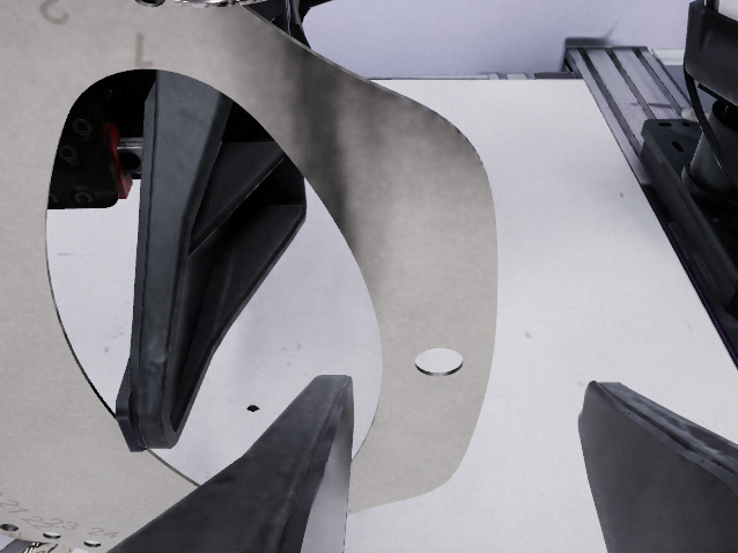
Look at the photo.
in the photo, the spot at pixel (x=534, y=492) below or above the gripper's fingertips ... below
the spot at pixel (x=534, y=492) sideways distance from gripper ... 6 centimeters right
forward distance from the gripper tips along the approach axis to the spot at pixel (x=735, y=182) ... 26 centimeters
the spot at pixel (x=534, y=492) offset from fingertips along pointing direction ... 9 centimeters
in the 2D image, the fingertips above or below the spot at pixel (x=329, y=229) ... below
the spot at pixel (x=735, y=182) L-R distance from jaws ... 20 centimeters right
